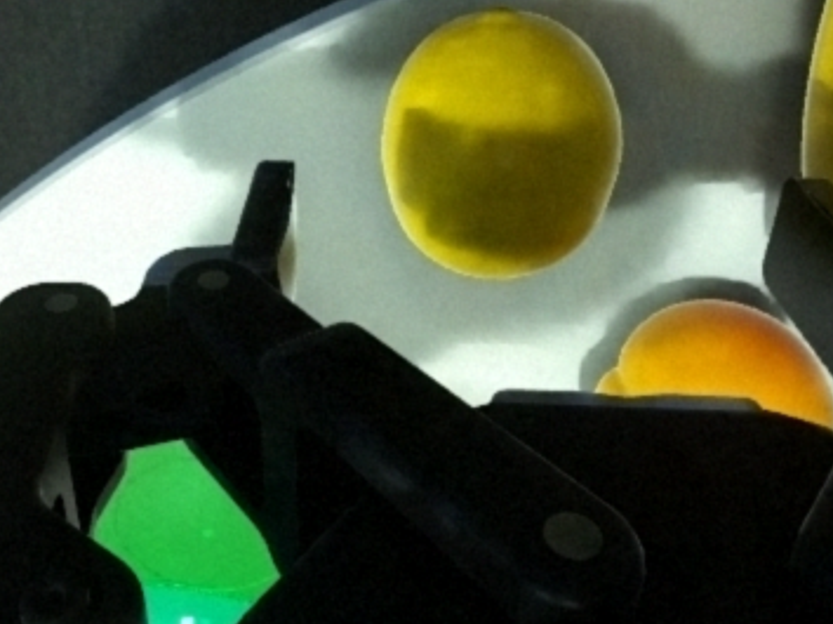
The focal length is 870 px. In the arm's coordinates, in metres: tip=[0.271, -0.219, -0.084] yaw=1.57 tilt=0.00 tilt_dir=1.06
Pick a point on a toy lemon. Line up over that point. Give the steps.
Toy lemon: pixel (495, 158)
Where the gripper would land: (519, 171)
Offset right in the picture: about -0.004 m
Offset up in the picture: about 0.002 m
Picture right, in the arm's axes = (cos(yaw), sin(yaw)) = (cos(1.57), sin(1.57)) = (0.001, 1.000)
Picture up, in the arm's axes = (-sin(yaw), cos(yaw)) = (-1.000, 0.001)
Move = offset right * picture right + offset up * picture up = -0.004 * (0.001, 1.000) + 0.002 * (-1.000, 0.001) = (-0.002, -0.004) m
Target = tip + move = (0.271, -0.219) + (-0.002, -0.004) = (0.269, -0.223) m
Length of the move = sqrt((-0.002)^2 + (-0.004)^2) = 0.004 m
Lined up before moving (within 0.02 m)? 0.004 < 0.02, so yes
